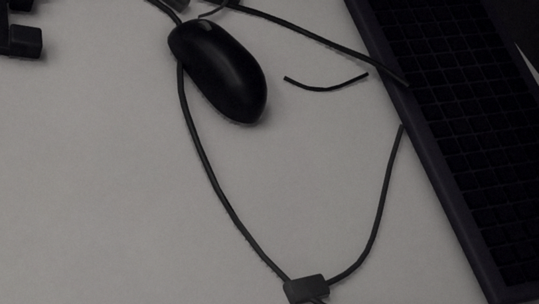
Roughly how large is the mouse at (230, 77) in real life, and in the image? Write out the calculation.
Physical span ≈ 11.2 cm
Edges: (183, 22), (262, 116)
Span in the image = √((262 − 183)² + (116 − 22)²) = 123 px
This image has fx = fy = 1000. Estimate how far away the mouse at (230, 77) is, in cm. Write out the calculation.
Distance = focal length × physical span / span in the image = 1000 × 11.2 / 123 = 91.1 cm
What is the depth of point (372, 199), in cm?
88.7
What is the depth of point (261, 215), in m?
0.837
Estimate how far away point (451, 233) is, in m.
0.897
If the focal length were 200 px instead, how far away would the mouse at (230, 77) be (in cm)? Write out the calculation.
Distance = focal length × physical span / span in the image = 200 × 11.2 / 123 = 18.2 cm
